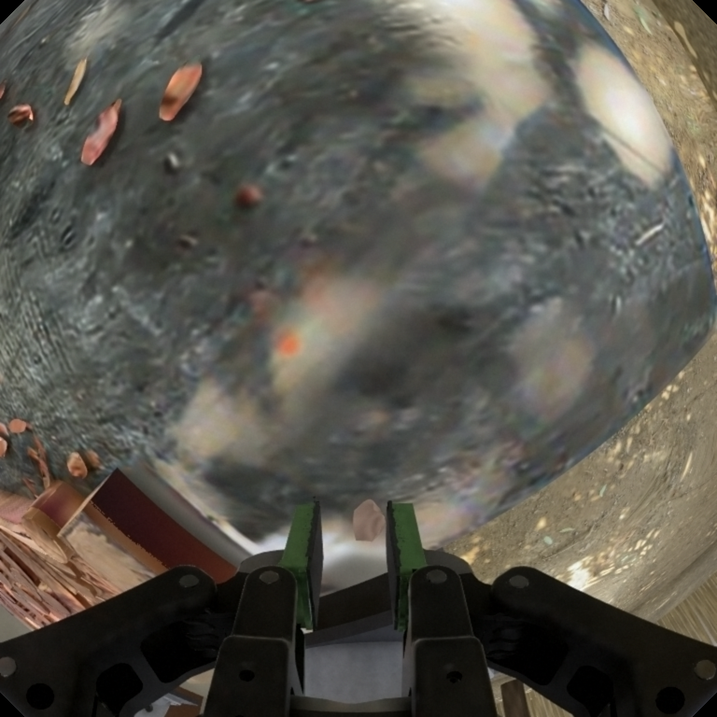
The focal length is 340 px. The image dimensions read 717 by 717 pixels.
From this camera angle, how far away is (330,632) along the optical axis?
186mm

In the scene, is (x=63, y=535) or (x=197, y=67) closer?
(x=197, y=67)

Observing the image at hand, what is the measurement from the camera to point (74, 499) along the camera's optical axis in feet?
0.46

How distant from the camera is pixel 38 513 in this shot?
0.11 metres

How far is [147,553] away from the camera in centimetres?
12.0

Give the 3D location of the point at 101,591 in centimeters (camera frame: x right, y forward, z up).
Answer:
(-17.5, 14.3, -15.8)

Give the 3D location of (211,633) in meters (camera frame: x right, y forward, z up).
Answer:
(-0.033, 0.053, -0.062)

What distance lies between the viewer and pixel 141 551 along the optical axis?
0.12 m

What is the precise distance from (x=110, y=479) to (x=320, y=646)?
0.19m

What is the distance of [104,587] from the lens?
140mm

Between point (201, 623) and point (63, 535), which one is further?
point (63, 535)

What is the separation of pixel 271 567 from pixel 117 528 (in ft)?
0.35

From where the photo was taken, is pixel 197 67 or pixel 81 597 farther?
pixel 81 597

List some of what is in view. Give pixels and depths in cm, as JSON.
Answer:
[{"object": "wood chip", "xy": [90, 151], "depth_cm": 8.3}]

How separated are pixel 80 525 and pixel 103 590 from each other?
0.09 meters

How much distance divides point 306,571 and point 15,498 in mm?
274

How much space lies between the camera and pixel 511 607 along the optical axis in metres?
0.05

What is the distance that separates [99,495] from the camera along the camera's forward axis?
0.12 meters
